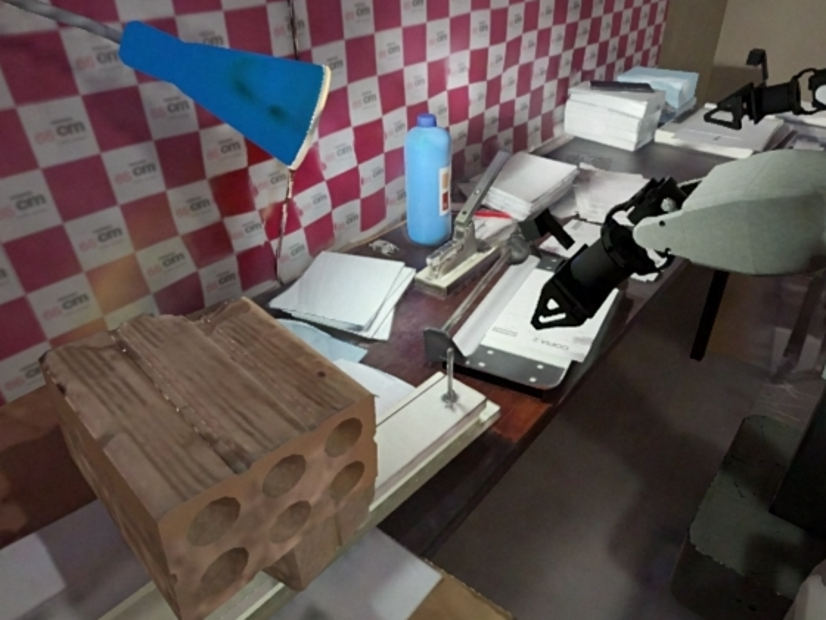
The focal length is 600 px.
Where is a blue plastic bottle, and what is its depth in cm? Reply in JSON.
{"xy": [421, 170], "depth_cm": 99.8}
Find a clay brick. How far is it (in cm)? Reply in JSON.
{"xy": [180, 479], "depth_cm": 31.3}
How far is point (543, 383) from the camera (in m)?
0.745
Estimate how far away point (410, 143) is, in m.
0.983
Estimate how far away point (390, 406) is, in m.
0.641
